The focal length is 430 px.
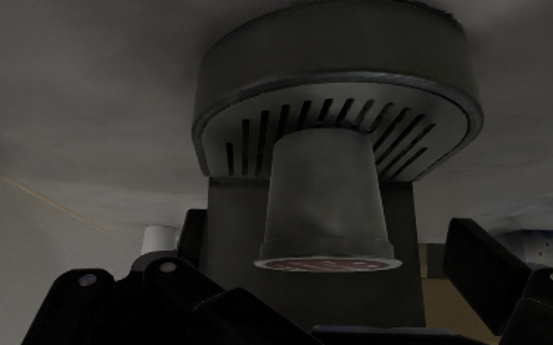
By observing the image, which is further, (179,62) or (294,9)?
(179,62)

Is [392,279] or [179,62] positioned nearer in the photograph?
[179,62]

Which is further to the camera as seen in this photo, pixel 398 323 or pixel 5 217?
pixel 5 217

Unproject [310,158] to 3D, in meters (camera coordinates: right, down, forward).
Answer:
(0.011, -0.005, 0.145)

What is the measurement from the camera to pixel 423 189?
1.130 ft

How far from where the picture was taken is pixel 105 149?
0.848ft

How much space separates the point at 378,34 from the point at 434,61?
1.8 centimetres

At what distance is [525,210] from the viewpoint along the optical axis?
1.348 feet

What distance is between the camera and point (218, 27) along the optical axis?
0.146 meters

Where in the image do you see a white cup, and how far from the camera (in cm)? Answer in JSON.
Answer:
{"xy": [335, 179], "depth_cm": 14.1}

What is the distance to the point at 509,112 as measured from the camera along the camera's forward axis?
0.213 meters

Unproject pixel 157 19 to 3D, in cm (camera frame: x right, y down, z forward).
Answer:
(-4.0, -5.1, 14.1)

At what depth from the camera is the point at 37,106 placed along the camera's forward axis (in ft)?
0.662

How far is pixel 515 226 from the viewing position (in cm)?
48.6

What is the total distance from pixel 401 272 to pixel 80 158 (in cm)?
20.7

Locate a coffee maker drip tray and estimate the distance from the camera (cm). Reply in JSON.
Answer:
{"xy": [320, 75], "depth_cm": 12.1}

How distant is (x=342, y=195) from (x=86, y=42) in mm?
107

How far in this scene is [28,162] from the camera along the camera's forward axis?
0.927ft

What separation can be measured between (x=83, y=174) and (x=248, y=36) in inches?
8.84
